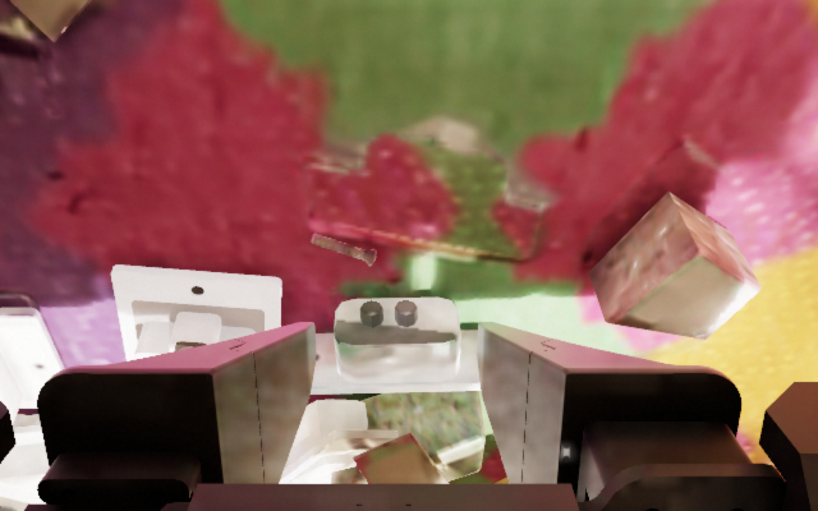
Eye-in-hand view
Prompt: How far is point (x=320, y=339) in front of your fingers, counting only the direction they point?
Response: Approximately 0.020 m

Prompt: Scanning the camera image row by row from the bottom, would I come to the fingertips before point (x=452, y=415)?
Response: No

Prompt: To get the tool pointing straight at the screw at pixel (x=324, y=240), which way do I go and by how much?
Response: 0.018 m left / 0.024 m up

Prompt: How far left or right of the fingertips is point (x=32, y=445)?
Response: 0.111 m left

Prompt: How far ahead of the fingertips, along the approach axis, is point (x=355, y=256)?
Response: Approximately 0.007 m

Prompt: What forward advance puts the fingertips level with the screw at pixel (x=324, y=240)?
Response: Approximately 0.006 m

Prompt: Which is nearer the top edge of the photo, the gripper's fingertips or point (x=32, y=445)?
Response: The gripper's fingertips

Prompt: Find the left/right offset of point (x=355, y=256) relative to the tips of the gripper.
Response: 0.010 m left

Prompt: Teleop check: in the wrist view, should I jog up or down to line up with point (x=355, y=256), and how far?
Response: 0.019 m up

